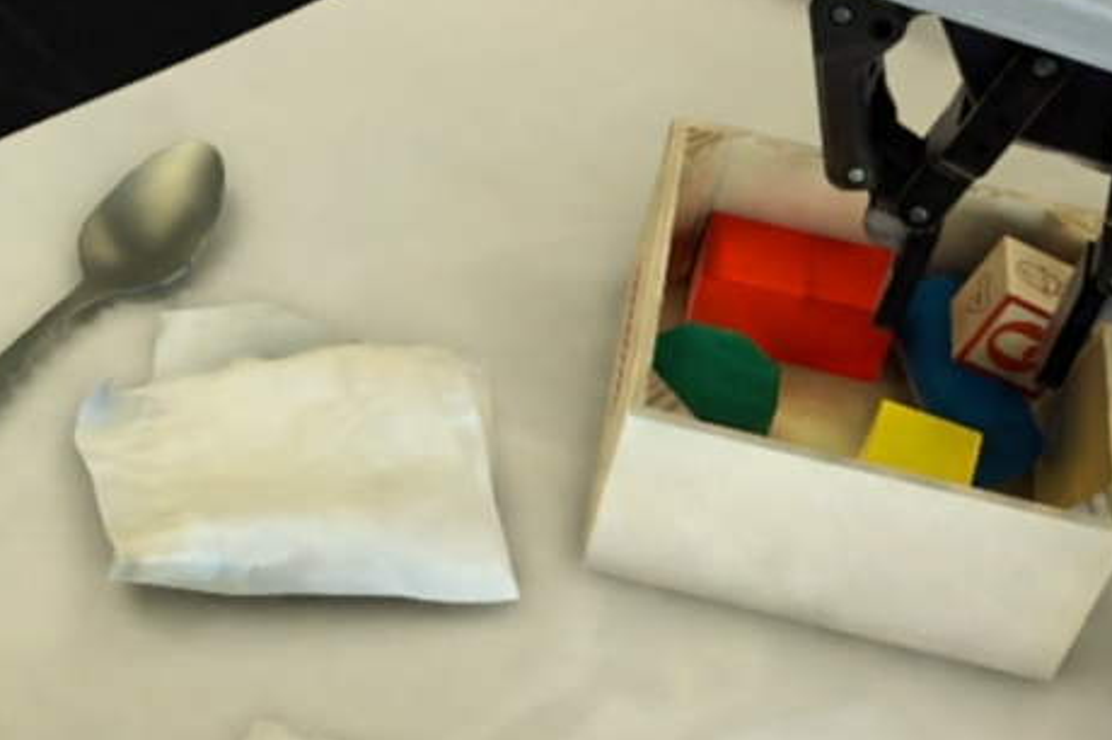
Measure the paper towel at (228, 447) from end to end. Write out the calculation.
Actual size ≈ 11.6 cm
Endpoints: (77, 442), (493, 456)
Apparent size = √((493 − 77)² + (456 − 442)²) = 416 px
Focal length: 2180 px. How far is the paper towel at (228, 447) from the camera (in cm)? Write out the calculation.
Depth = focal length × actual size ÷ apparent size = 2180 × 11.6 ÷ 416 = 60.8 cm
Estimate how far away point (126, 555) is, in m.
0.565
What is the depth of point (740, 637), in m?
0.598
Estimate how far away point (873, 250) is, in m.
0.671
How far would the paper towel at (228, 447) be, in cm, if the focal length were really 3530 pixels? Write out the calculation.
Depth = focal length × actual size ÷ apparent size = 3530 × 11.6 ÷ 416 = 98.4 cm
